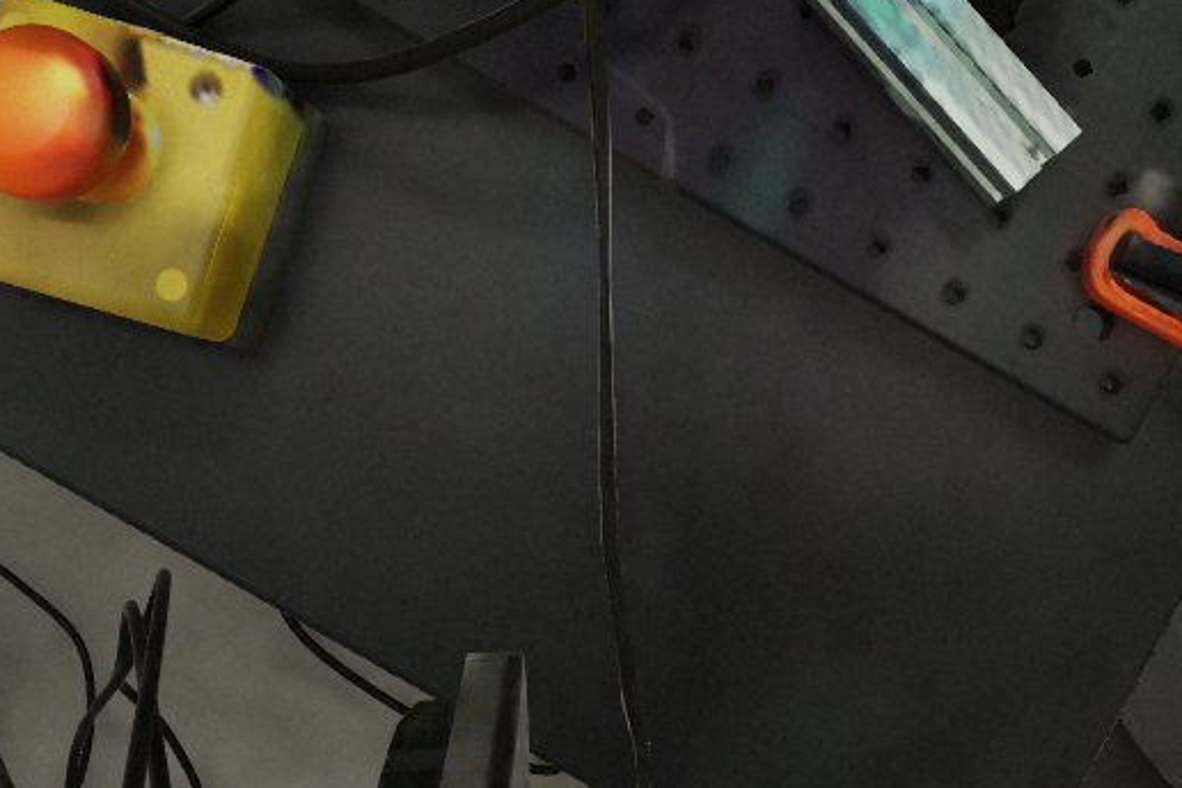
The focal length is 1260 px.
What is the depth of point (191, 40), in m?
0.362
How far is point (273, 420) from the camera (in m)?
0.363
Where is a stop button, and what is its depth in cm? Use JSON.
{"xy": [120, 122], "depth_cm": 28.6}
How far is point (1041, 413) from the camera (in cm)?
36.6
